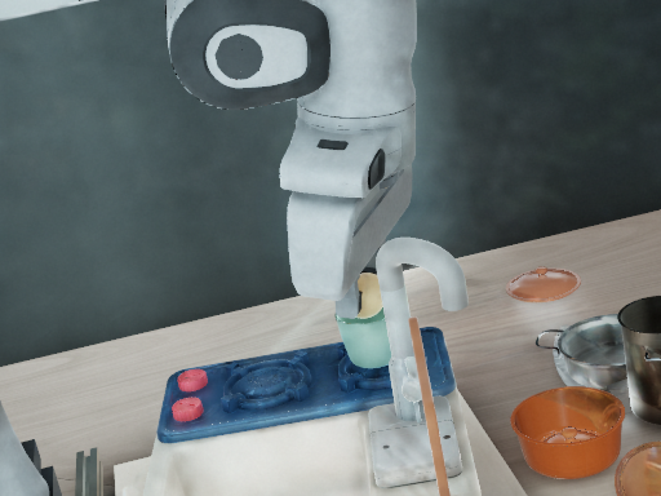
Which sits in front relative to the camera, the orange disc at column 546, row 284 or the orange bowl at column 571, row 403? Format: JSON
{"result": "orange bowl"}

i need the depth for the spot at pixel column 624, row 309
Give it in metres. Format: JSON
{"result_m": 1.11}

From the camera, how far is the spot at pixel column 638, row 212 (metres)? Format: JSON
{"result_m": 1.53}

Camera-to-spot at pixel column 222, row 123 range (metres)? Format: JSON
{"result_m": 1.41}

